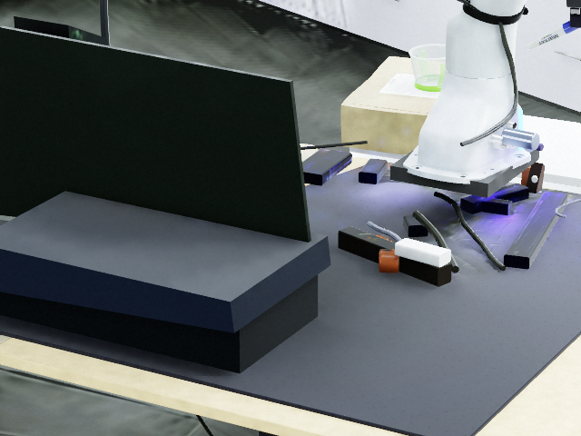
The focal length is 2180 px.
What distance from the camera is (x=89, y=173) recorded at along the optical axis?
3240mm

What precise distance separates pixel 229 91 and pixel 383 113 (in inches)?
38.13

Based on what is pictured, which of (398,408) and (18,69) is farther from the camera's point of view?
(18,69)

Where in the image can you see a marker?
[544, 40]

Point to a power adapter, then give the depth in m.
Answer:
(405, 247), 3.253 m

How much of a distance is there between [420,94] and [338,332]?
1.085 m

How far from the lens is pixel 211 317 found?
291.2 cm

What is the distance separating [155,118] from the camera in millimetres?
3146

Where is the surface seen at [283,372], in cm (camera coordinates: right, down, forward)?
(-0.9, 21.0, 296.1)

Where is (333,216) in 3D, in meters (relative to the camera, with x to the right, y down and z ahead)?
(0.069, -0.002, 3.506)

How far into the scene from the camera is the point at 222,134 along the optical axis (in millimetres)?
3096

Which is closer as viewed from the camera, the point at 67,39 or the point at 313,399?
the point at 313,399

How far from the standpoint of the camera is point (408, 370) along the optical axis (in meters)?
2.969

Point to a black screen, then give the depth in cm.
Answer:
[189, 148], 313.3 cm

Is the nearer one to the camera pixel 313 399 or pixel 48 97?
pixel 313 399

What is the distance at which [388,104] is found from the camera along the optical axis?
403.2cm

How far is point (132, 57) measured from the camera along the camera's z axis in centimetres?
313.1

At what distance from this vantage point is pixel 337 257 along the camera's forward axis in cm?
334.5

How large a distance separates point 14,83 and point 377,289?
62.3 cm

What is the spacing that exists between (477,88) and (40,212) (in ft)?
2.407
